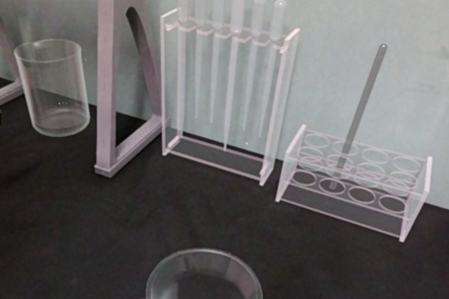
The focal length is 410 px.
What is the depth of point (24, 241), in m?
0.454
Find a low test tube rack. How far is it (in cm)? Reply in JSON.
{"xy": [400, 214], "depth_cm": 46.1}
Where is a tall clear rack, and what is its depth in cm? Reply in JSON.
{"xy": [247, 167], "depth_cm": 56.0}
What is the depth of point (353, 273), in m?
0.436
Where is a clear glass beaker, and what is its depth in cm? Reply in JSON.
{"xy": [52, 96], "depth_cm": 57.6}
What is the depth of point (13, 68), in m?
0.713
